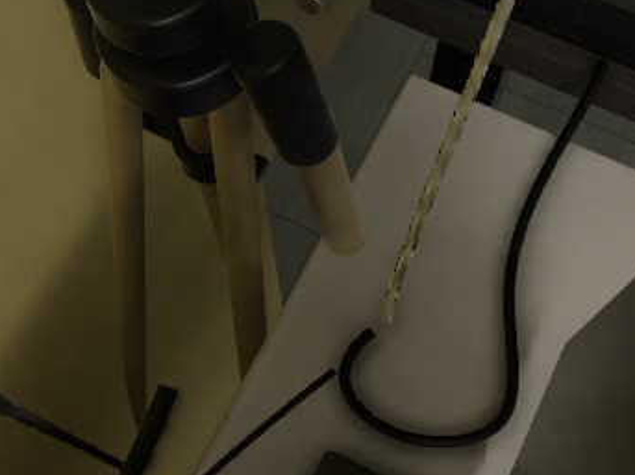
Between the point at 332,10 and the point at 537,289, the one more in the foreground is the point at 537,289.
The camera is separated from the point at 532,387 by 41.3 cm.
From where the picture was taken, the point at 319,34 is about 121.7 cm away.
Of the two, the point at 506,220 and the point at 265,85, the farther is the point at 506,220.
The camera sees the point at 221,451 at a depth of 40.3 cm.
